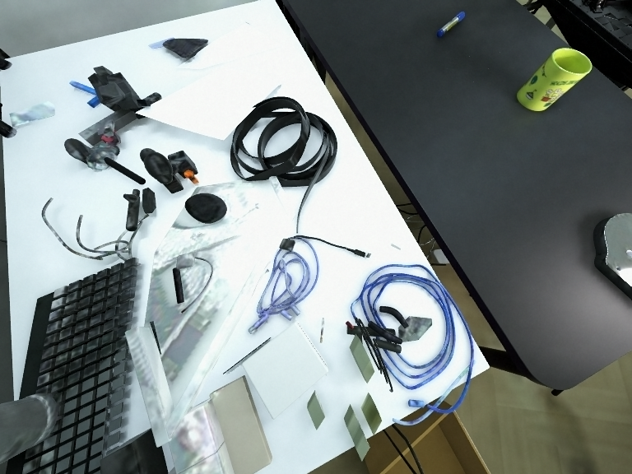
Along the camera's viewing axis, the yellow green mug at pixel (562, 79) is fifty centimetres out.
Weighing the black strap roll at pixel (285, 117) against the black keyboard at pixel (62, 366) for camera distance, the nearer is the black keyboard.
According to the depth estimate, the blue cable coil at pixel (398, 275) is forty-five centimetres from the camera.
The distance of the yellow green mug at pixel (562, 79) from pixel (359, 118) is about forty-five centimetres.
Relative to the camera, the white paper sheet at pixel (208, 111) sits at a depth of fifty-five centimetres.
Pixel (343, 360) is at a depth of forty-one centimetres.
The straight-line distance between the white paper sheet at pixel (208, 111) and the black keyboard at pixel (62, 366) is fifty-eight centimetres.
